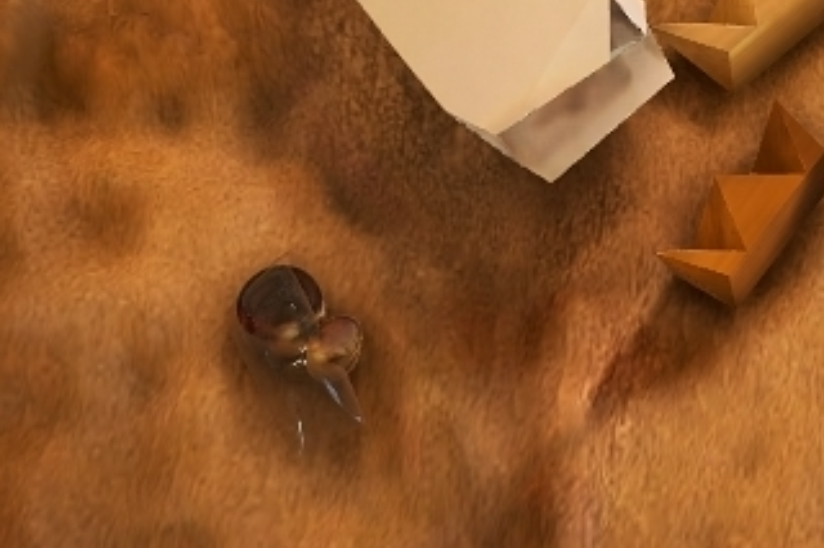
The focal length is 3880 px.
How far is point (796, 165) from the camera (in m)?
1.056
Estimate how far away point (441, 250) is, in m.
1.074
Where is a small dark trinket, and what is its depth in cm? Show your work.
Pixel: (312, 376)
Endpoints: (264, 270), (348, 431)
Apparent span = sqrt((348 - 264)^2 + (431 - 270)^2) = 182 px
True span: about 5.0 cm
Depth = focal length * true span / apparent span = 3880 * 5.0 / 182 = 106.6 cm
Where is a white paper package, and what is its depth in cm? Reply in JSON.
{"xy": [549, 63], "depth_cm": 101.3}
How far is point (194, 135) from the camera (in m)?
1.097
